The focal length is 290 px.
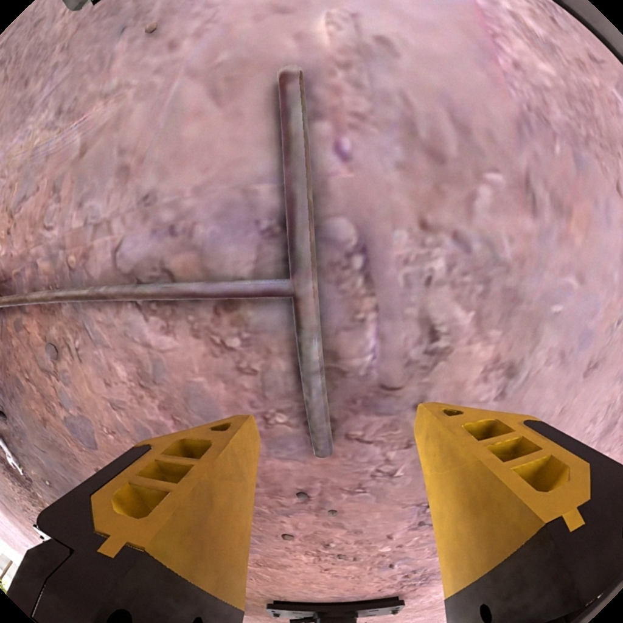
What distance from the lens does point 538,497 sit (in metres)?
0.029

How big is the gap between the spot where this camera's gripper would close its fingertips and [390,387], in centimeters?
5.2

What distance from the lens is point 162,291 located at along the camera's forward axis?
0.369ft

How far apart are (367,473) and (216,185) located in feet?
0.571

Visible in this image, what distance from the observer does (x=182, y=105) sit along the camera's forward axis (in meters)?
0.098

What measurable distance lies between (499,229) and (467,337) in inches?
2.13

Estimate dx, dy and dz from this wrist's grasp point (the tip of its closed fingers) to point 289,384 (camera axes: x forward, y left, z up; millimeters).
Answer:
(46, 19, 2)

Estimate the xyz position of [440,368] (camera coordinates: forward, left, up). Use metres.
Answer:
(0.127, -0.062, -0.027)

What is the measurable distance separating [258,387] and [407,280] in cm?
8.6

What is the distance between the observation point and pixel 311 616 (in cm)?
25.3

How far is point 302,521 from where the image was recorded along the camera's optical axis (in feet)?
0.571

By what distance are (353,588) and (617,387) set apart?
0.353 metres

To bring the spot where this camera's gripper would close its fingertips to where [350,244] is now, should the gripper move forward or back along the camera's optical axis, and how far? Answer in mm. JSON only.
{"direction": "forward", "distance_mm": 26}

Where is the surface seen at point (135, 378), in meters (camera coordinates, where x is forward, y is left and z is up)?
(0.144, 0.103, -0.039)

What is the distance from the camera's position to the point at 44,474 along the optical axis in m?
0.200

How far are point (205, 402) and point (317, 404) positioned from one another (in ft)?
0.199

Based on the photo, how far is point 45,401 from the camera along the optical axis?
0.518ft

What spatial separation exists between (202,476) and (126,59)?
19.0cm

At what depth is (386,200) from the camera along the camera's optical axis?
109 mm

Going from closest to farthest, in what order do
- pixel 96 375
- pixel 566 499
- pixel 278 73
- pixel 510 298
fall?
pixel 566 499 < pixel 278 73 < pixel 510 298 < pixel 96 375

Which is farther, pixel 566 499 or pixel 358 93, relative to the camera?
pixel 358 93

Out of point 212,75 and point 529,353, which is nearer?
point 212,75

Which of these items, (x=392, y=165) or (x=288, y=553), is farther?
(x=288, y=553)

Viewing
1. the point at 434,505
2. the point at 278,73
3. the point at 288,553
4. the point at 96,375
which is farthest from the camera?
the point at 288,553

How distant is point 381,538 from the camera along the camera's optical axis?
182 millimetres

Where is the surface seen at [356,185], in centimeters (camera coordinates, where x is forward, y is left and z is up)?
(10.8, -1.8, 5.1)

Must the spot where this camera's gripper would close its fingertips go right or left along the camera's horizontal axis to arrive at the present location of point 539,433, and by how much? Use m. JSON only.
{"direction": "right", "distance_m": 0.045}
